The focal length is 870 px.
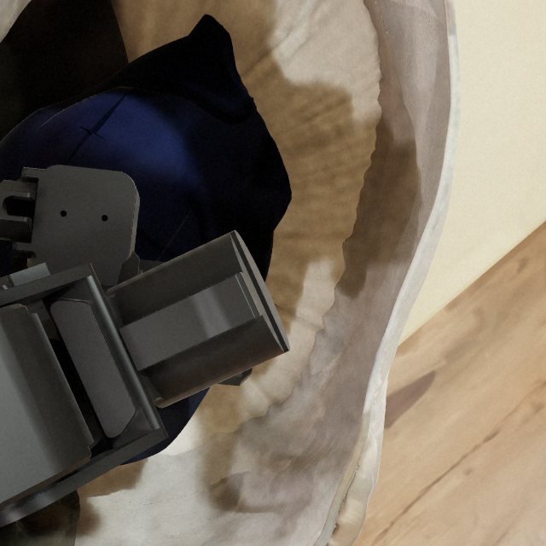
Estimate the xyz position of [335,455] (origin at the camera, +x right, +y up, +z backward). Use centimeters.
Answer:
(3.4, -9.9, -47.3)

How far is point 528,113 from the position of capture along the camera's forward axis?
0.851 metres

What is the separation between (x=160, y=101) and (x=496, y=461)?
87.1cm

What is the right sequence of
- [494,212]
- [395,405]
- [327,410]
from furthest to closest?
[395,405], [494,212], [327,410]

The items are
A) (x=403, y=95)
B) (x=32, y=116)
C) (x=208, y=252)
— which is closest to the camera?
(x=208, y=252)

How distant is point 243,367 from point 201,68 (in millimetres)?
350

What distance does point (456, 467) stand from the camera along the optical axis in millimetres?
1259

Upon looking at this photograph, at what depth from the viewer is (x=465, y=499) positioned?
4.119ft

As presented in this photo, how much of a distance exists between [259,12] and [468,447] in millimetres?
779

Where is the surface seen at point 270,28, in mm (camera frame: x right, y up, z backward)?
(-2, 200, -716)

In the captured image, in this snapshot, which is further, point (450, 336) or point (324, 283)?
point (450, 336)

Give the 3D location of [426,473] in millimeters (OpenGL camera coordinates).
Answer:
(220, -286, -1249)

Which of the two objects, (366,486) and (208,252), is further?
(366,486)

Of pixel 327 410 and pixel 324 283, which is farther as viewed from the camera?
pixel 324 283

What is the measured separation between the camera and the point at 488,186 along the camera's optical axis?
83.4 cm

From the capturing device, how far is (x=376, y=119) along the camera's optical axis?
65.6 cm

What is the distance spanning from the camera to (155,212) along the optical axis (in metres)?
0.572

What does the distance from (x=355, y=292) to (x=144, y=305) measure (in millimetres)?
296

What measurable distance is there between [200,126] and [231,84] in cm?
6.4

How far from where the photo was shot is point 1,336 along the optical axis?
0.969 ft

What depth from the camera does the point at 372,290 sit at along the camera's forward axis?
58.4cm

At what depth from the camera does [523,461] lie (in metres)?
1.278

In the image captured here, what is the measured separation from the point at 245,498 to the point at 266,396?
0.119 m
